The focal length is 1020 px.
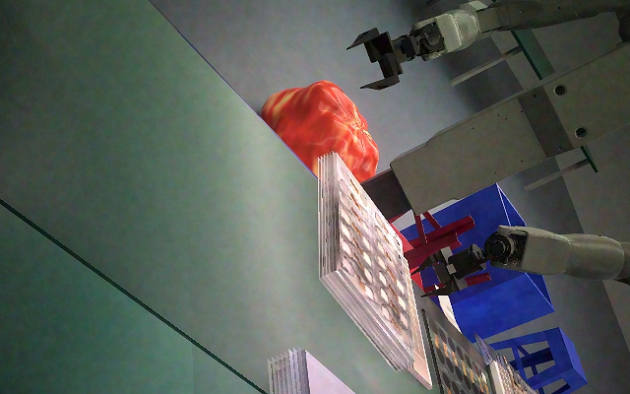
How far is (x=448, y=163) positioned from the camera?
275.5 centimetres

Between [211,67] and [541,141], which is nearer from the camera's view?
[211,67]

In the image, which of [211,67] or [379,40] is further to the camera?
[379,40]

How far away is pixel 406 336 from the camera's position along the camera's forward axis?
7.350 ft

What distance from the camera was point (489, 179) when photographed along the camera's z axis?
2.734m

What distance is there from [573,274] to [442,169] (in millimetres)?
548

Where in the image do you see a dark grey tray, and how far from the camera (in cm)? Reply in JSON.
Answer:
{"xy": [428, 331], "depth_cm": 256.2}

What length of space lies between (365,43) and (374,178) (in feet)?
1.875

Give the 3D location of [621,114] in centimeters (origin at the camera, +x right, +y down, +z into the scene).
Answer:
(76.7, -20.6, 255.7)

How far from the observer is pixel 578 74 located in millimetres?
2566

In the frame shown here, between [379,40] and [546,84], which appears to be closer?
[379,40]

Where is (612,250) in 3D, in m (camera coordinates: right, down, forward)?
(0.686, 0.124, 2.354)

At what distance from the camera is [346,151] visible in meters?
4.143

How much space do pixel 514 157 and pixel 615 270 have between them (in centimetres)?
47.0

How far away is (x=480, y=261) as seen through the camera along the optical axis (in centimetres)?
225.7

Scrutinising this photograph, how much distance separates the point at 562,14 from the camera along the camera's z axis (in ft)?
8.787

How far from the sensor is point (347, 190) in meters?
2.331

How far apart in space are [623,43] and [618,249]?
1.801 ft
